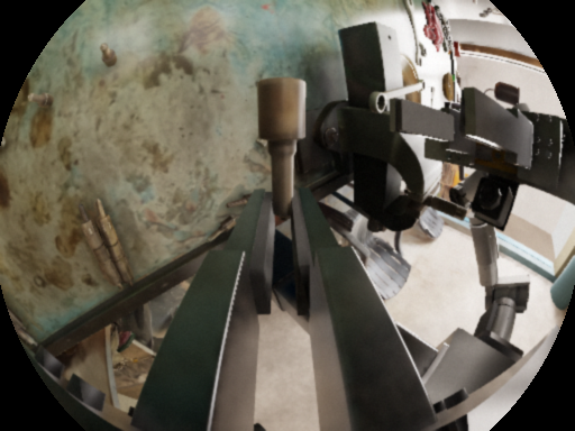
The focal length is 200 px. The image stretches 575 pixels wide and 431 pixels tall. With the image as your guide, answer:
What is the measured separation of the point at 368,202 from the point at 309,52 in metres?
0.256

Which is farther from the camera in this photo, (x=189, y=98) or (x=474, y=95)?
(x=189, y=98)

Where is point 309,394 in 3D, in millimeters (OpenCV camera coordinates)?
(140, 1148, 945)

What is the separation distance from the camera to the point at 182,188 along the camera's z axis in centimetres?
20.9

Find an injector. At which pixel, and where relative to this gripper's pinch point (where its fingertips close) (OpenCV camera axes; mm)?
(120, 262), offset (-187, 56, 96)

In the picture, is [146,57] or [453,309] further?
[453,309]

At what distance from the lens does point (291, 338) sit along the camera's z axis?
132.1 centimetres

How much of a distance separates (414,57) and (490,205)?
628mm

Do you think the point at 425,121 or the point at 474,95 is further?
the point at 425,121

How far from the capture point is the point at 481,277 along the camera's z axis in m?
0.400

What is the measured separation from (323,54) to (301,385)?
61.60 inches

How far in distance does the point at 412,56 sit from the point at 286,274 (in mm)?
747

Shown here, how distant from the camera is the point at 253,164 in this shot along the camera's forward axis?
0.253 meters

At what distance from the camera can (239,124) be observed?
22.1 cm

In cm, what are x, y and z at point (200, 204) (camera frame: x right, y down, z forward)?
(-10.5, -1.3, 23.0)

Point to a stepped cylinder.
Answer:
(285, 99)

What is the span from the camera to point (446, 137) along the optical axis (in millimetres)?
77

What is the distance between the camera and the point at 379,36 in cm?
15.9

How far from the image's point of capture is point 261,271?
0.036 meters
